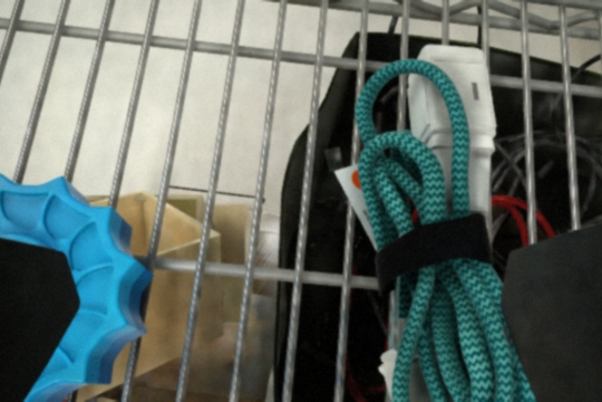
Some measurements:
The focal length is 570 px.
Along the gripper's pointing direction, the teal cable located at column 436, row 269 lies ahead of the fingertips by 8 cm.
To be in line with the teal cable, the fingertips should slide 4 cm to the right.
The z-distance from the camera to pixel column 120, row 40 is 27 cm.
Pixel column 330, row 184 is located 37 cm from the end effector's fingertips.
Aligning the TCP with pixel column 120, row 40 requires a shift to the left.
